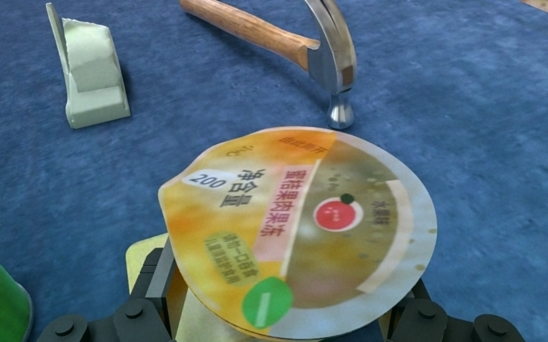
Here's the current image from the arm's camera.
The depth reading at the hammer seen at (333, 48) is 0.29 metres.
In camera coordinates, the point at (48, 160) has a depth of 0.32 metres.
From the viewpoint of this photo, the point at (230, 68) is 0.40 metres away.
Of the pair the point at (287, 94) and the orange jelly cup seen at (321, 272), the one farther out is the point at (287, 94).
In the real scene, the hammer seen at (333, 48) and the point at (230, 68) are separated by 0.14 metres, point to point.
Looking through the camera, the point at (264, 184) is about 0.16 metres away.
